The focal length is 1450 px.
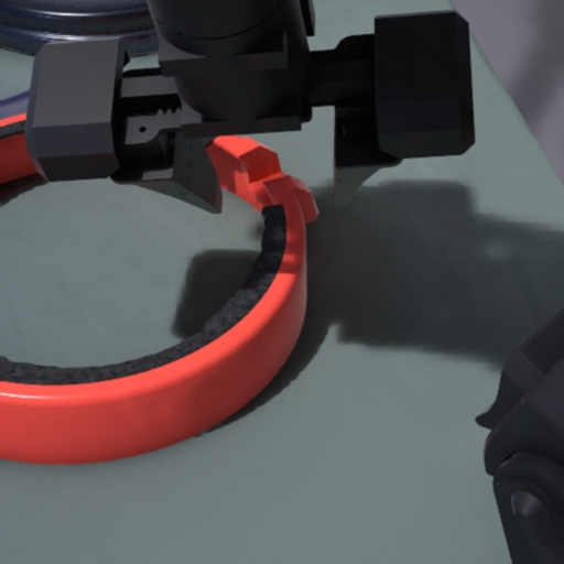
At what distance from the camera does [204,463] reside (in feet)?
2.18

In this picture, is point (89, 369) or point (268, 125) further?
point (89, 369)

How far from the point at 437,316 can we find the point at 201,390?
0.460ft

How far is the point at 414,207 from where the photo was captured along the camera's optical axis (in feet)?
2.61

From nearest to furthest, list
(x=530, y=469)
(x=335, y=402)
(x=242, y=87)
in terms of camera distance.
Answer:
(x=530, y=469)
(x=242, y=87)
(x=335, y=402)

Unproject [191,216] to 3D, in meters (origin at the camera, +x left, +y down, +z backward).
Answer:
(0.050, -0.036, -0.792)

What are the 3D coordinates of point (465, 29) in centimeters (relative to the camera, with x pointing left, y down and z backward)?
(-7.6, -10.4, -59.8)

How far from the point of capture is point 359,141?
0.61 metres

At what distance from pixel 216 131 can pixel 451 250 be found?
218mm

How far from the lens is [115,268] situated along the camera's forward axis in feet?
2.50

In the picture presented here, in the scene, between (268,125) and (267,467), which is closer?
(268,125)

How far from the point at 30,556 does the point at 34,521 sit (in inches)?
0.75

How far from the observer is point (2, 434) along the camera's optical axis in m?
0.65

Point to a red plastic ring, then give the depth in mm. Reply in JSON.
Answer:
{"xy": [120, 422], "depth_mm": 649}

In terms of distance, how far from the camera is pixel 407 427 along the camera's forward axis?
677mm

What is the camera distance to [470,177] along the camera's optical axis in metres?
0.81

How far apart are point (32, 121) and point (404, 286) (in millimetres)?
232

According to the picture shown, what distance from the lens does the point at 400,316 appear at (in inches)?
28.82
